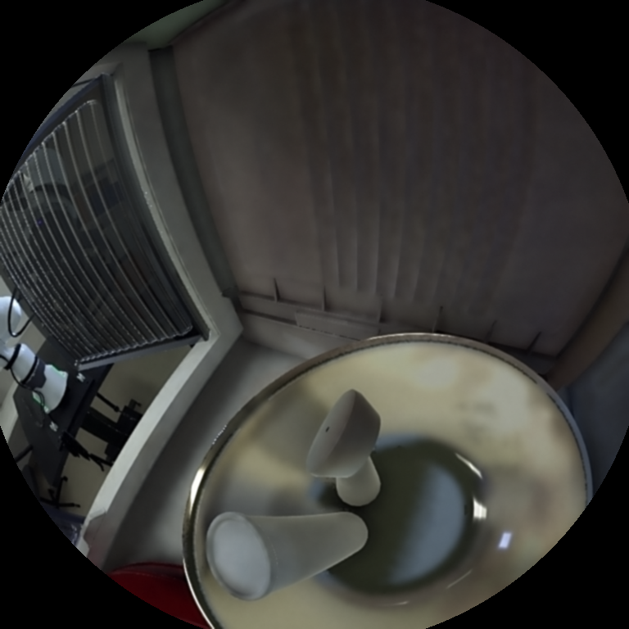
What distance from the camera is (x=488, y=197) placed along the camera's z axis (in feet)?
0.229

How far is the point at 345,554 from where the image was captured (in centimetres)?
6.3

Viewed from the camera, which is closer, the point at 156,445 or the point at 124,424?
the point at 156,445

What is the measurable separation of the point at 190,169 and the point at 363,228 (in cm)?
11.9

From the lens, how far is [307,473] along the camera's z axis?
11.8 centimetres

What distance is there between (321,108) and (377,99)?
0.025 metres

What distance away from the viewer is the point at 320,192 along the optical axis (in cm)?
10.3

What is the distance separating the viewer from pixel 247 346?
21.1 cm

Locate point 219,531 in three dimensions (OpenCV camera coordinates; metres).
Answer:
(-0.036, 0.081, 0.053)

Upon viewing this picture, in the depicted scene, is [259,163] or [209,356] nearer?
[259,163]

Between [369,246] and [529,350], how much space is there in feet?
0.417

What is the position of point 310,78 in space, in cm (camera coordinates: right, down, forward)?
(-0.2, -10.2, 6.1)

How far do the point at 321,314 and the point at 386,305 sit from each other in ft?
0.147

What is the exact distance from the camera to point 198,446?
14.2 cm

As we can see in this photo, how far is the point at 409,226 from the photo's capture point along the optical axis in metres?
0.097

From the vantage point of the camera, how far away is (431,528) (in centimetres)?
8.4
